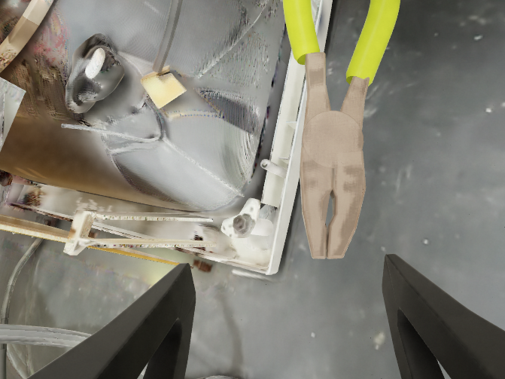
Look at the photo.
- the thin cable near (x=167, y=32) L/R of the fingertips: left
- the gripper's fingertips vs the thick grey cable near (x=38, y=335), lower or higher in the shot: higher
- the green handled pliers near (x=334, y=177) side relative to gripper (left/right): right
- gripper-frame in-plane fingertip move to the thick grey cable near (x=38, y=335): 9.3 cm left, 4.1 cm down
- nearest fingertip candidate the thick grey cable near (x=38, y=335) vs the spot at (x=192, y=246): the thick grey cable near (x=38, y=335)
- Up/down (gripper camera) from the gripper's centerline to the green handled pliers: up
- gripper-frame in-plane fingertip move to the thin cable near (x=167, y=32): 5.7 cm left, 5.4 cm up
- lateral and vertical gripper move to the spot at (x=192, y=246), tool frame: 6.1 cm left, 7.9 cm down
